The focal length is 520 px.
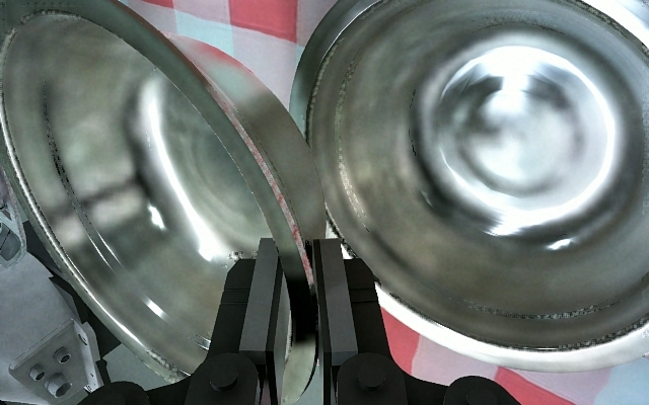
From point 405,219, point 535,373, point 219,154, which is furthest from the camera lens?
point 535,373

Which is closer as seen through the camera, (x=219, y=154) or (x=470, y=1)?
(x=470, y=1)

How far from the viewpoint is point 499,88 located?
178 millimetres

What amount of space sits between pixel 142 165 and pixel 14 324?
1.572 ft

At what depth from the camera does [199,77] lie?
3.89 inches

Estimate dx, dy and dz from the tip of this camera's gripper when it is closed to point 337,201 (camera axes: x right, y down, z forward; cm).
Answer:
(1.0, -2.0, 6.9)

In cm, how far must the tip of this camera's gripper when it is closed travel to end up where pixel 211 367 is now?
3.9

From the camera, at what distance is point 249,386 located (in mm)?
92

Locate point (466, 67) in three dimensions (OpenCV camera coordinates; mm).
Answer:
(50, -47, 182)

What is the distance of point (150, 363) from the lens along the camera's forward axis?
187mm

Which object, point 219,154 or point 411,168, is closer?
point 219,154

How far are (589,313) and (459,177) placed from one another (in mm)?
68

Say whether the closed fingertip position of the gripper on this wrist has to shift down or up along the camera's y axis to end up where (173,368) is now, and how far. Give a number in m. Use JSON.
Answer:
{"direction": "down", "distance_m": 0.037}

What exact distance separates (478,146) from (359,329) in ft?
0.36

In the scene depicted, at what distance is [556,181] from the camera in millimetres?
182

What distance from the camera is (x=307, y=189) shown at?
0.434ft

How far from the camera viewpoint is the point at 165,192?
0.665 ft

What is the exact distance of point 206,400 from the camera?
9.0 cm

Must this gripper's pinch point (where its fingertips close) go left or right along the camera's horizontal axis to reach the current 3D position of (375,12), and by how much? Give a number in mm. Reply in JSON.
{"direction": "right", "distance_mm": 20}

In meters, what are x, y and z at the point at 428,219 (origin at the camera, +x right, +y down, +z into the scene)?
(0.042, 0.007, 0.211)

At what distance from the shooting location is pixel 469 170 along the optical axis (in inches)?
7.92

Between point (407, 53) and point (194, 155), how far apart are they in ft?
0.27

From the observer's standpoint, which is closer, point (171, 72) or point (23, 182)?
point (171, 72)

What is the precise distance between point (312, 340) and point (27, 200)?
125 millimetres

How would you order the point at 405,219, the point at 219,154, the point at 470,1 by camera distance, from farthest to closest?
the point at 405,219, the point at 219,154, the point at 470,1

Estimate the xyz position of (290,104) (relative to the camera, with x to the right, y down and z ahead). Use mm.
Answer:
(-12, -34, 180)

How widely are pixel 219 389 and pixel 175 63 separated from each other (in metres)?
0.06
